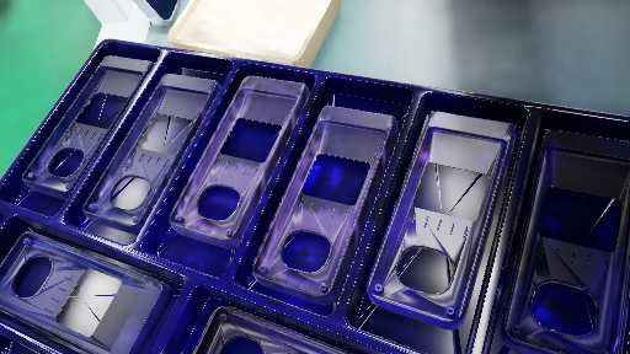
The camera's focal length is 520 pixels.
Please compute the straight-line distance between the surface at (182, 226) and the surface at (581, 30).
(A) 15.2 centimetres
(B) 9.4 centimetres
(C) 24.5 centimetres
(C) 24.5 centimetres

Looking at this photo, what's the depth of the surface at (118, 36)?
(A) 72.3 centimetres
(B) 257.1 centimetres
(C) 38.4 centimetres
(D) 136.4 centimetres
(C) 38.4 centimetres

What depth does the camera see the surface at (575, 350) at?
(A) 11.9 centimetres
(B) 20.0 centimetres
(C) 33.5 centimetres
(B) 20.0 centimetres

